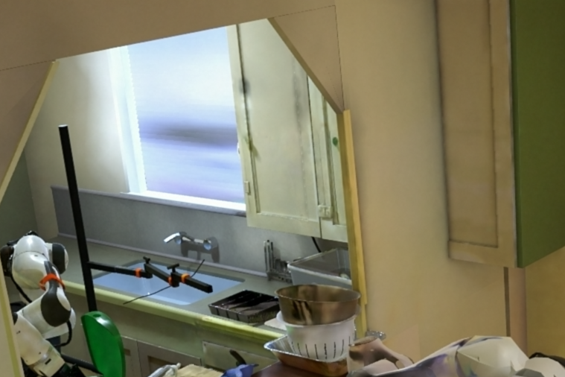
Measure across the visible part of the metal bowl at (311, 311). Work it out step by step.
Actual span ≈ 23.2 cm
Edge pixels: (279, 305), (356, 305)
Span in pixels = 356 - 279 = 77 px
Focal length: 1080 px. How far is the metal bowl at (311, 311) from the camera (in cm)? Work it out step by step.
Distance from the camera = focal length * actual span / span in pixels = 1080 * 23.2 / 77 = 325.4 cm
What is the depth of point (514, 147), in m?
3.38
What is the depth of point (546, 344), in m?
4.05
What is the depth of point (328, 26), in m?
3.07
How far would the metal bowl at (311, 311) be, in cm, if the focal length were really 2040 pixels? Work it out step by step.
Distance from the camera = focal length * actual span / span in pixels = 2040 * 23.2 / 77 = 614.6 cm
